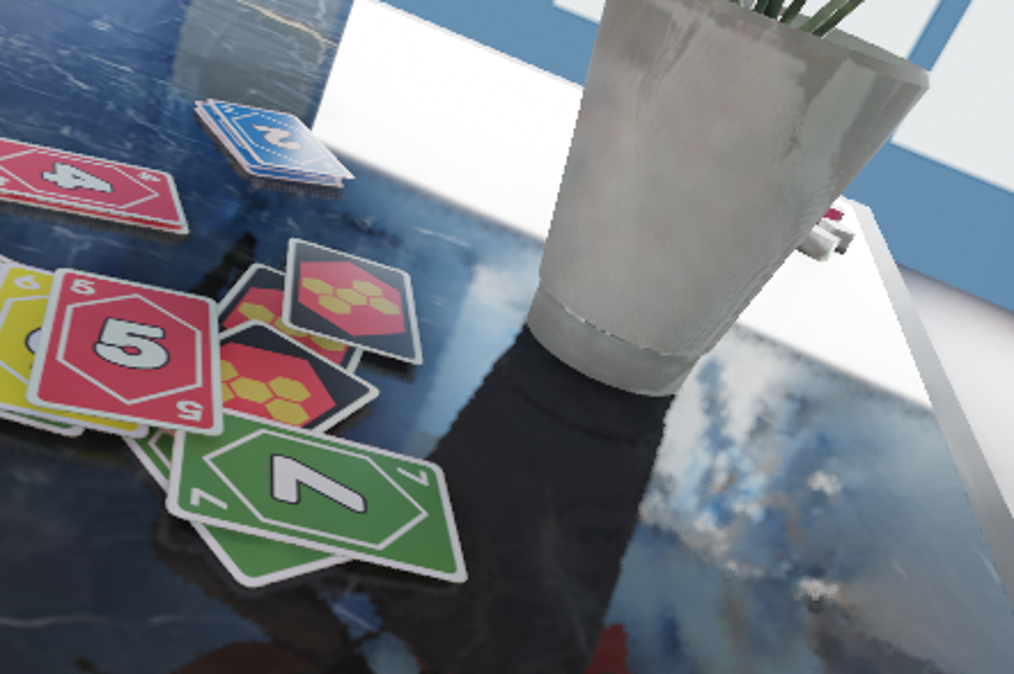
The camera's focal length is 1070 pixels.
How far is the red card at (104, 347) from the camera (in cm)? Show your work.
Physical span ≈ 5.6 cm
Edges: (39, 334), (219, 370)
Apparent span = √((219 - 39)² + (370 - 334)²) = 184 px
Depth = focal length · physical span / apparent span = 1070 · 5.6 / 184 = 32.6 cm
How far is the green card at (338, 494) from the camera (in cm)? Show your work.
Physical span ≈ 8.6 cm
Edges: (172, 455), (454, 522)
Apparent span = √((454 - 172)² + (522 - 455)²) = 290 px
Depth = focal length · physical span / apparent span = 1070 · 8.6 / 290 = 31.7 cm
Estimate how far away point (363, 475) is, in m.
0.33
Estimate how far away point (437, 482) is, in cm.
33.7
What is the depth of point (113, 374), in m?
0.32
